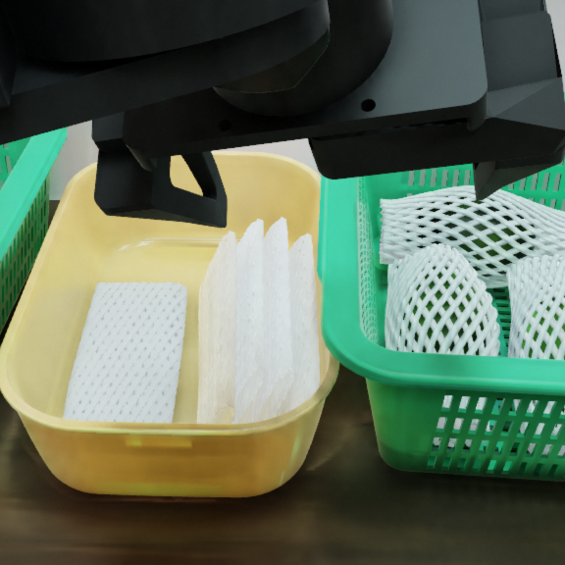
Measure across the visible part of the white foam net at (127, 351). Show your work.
Actual size ≈ 6.1 cm
Edge pixels: (78, 345), (181, 358)
Size in pixels = √((181 - 78)² + (358 - 345)²) = 104 px
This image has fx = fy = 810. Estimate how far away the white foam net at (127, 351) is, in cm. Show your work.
Distance = focal length × actual size / size in pixels = 810 × 6.1 / 104 = 47.5 cm
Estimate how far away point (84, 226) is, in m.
0.521
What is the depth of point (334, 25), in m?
0.195
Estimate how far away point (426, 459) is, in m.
0.395
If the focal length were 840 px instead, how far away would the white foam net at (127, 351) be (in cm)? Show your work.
Distance = focal length × actual size / size in pixels = 840 × 6.1 / 104 = 49.3 cm
